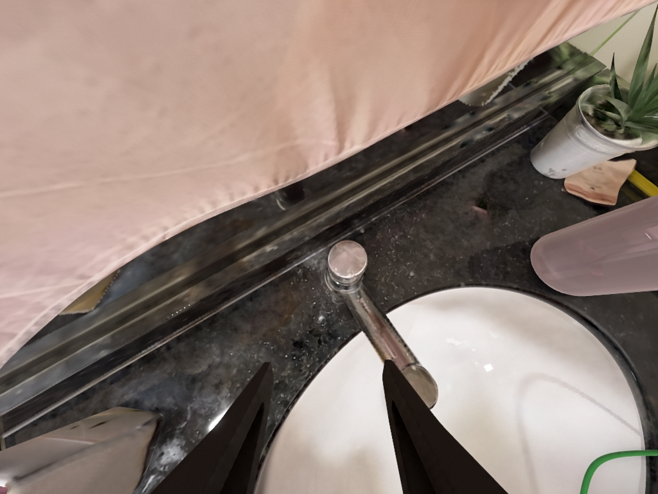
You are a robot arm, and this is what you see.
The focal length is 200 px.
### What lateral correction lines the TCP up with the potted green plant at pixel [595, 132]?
Right: 27.1cm

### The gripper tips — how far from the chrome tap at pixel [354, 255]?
8.0cm

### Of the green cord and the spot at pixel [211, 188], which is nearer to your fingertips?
The spot at pixel [211, 188]

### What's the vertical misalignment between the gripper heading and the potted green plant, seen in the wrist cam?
Up: 11.6cm

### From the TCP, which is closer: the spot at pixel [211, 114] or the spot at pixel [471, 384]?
The spot at pixel [211, 114]

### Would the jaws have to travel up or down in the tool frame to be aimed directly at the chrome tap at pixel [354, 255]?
Up

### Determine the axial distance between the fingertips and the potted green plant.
16.8cm

